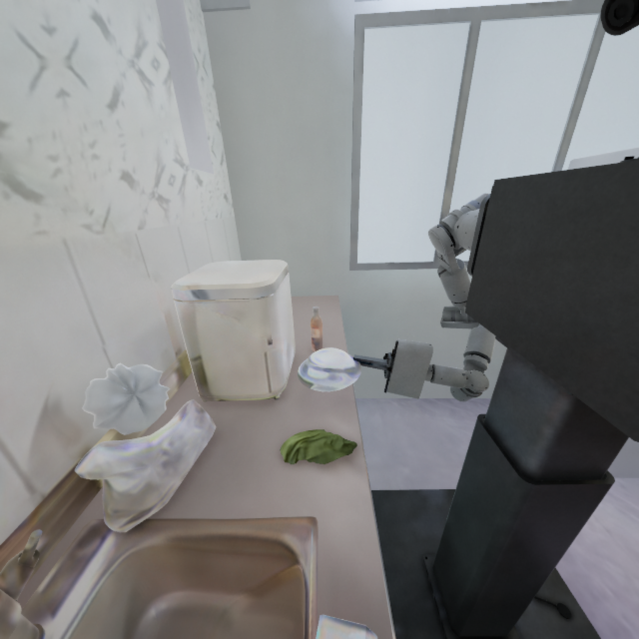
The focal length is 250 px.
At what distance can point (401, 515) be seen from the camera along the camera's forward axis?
86.7 cm

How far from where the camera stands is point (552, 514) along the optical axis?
1.346ft

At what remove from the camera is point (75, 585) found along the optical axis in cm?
36.4

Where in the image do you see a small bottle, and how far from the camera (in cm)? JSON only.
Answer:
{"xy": [315, 330], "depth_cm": 87.5}

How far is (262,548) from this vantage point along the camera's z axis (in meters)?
0.397

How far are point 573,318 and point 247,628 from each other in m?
0.682

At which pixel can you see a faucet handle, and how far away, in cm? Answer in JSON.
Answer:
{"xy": [12, 577], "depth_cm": 30.1}

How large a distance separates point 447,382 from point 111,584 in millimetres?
749

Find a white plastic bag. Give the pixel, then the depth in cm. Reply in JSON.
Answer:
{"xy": [134, 481], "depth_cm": 41.3}

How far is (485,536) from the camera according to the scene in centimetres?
48.0

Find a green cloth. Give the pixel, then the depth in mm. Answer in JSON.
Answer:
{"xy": [302, 447], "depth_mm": 530}

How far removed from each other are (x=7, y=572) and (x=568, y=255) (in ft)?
2.466

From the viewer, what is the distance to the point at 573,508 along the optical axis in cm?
40.3

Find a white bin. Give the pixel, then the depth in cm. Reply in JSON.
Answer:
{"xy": [233, 317], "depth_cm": 57.8}

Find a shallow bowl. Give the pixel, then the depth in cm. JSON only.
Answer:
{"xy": [319, 363], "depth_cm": 65.4}

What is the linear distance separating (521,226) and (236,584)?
715 millimetres

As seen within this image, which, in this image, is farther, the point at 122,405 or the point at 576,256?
the point at 122,405

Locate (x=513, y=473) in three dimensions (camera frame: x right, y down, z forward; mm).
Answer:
(308, 244, 404)

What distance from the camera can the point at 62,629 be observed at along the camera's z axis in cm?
32.7

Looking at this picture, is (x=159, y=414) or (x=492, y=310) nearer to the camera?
(x=492, y=310)

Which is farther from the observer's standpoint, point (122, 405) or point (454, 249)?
point (454, 249)

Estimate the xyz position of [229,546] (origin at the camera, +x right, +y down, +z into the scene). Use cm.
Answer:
(-14.2, 35.7, 40.1)

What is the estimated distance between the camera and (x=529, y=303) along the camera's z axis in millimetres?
344
